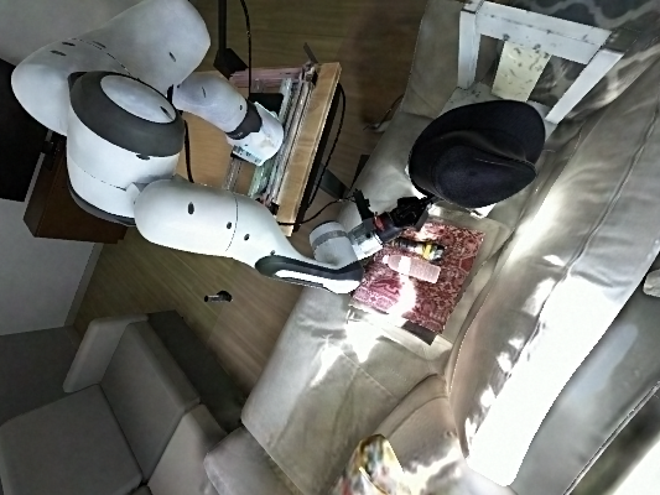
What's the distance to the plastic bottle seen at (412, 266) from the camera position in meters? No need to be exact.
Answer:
0.79m
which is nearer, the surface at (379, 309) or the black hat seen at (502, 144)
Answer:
The black hat seen at (502, 144)
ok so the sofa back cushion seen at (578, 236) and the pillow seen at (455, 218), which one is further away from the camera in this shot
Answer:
The pillow
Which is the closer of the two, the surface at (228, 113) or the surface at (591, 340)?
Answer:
The surface at (591, 340)
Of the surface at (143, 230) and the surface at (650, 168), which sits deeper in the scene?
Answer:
The surface at (650, 168)
